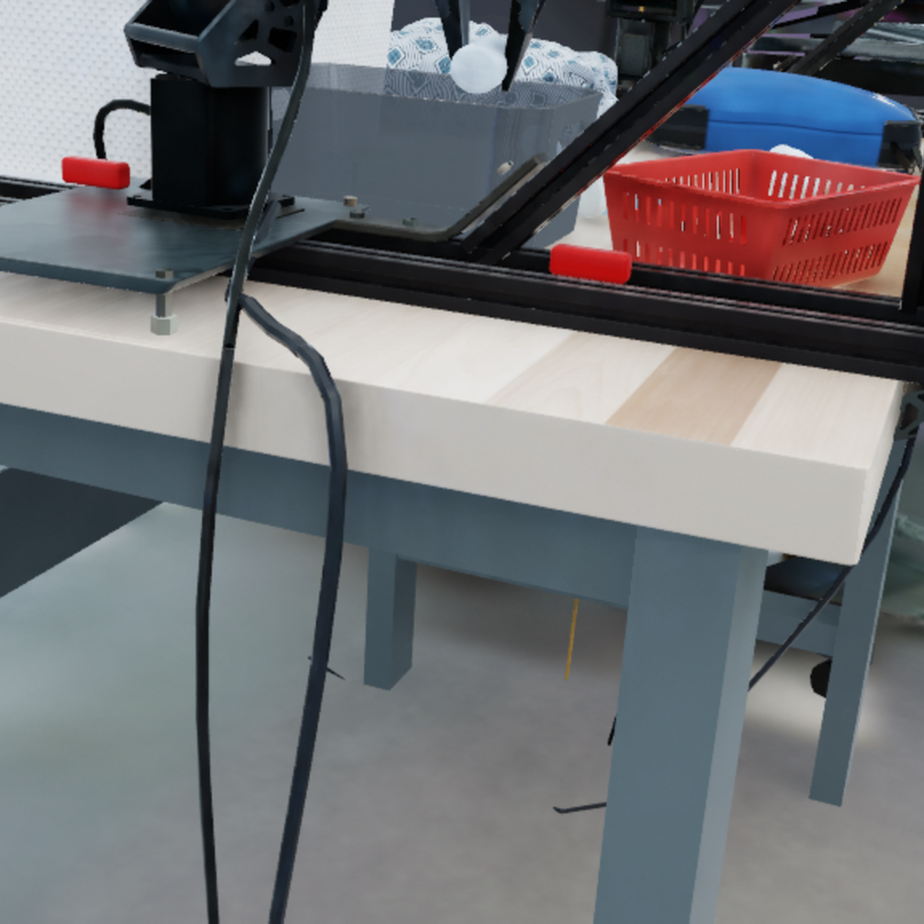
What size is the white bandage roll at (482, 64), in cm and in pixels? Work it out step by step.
Physical span ≈ 3.1 cm
Endpoints: (450, 64), (506, 64)
Span in the image = 506 - 450 = 56 px
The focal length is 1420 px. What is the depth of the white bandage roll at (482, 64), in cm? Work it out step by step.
Depth = focal length * physical span / span in the image = 1420 * 3.1 / 56 = 78.6 cm
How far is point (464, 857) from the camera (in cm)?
163.3
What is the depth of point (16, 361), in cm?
60.6
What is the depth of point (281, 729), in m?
1.870
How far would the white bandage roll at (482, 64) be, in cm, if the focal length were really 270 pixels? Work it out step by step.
Depth = focal length * physical span / span in the image = 270 * 3.1 / 56 = 14.9 cm
